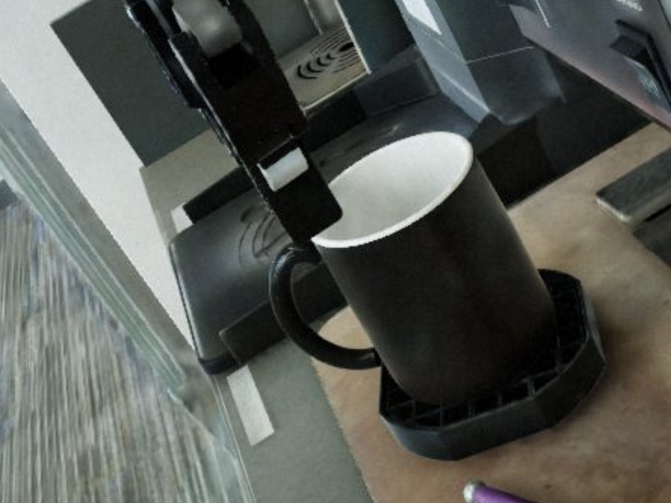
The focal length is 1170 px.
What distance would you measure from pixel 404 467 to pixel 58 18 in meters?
0.622

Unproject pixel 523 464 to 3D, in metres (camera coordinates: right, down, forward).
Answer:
(0.082, 0.093, 0.505)

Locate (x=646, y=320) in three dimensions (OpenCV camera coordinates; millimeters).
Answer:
(145, 33, 543)

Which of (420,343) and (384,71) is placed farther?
(384,71)

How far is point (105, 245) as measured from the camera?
2.266 metres

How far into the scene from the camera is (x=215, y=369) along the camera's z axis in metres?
0.700

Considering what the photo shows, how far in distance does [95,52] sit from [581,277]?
579 millimetres

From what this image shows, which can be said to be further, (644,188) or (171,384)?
(171,384)

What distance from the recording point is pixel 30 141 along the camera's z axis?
2156 millimetres

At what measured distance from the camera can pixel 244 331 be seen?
2.265ft

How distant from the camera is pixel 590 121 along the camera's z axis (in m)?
0.688

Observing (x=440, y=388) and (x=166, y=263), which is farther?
(x=166, y=263)

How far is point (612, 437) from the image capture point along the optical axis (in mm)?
492

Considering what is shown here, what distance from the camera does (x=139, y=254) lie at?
3.679 ft

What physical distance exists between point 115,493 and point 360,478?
6.072ft

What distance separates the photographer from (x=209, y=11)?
36.9 centimetres

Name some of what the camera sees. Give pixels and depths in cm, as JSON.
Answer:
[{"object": "mug", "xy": [466, 310], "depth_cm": 49.8}, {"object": "black drip tray", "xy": [470, 435], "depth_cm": 51.5}]

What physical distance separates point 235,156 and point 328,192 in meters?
0.041
